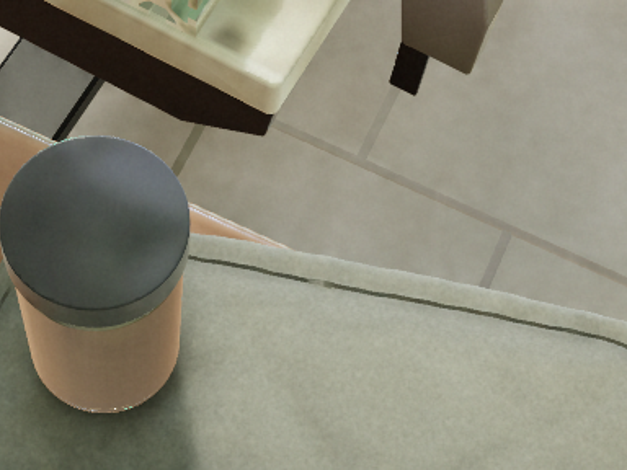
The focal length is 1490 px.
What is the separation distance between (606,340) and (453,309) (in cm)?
4.6

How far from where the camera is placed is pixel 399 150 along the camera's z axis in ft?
4.793

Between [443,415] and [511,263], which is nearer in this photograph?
[443,415]

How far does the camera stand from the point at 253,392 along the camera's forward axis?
0.425 metres

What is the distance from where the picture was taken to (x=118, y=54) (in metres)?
0.683

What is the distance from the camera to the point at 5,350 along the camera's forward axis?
424 mm

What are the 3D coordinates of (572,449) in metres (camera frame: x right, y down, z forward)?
(0.074, 0.061, 0.428)

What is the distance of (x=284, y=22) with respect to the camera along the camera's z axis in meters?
0.633

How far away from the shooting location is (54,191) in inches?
13.55

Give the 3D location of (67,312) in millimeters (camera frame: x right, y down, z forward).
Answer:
(-56, 18, 337)

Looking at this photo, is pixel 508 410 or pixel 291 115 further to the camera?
pixel 291 115

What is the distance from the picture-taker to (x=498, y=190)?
1.456 meters

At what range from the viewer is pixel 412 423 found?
0.426 m

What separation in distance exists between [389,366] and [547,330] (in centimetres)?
5.0

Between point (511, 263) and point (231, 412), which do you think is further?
point (511, 263)

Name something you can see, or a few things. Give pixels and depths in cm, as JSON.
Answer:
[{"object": "jar", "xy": [90, 253], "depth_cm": 33.9}]

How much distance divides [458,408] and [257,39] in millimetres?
248
